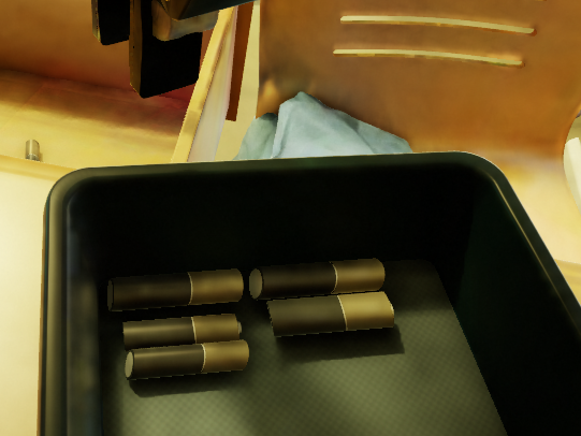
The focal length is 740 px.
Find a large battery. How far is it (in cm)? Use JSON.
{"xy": [130, 300], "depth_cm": 27.1}
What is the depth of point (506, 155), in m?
0.863
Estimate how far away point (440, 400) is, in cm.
26.5
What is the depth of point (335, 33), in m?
0.803
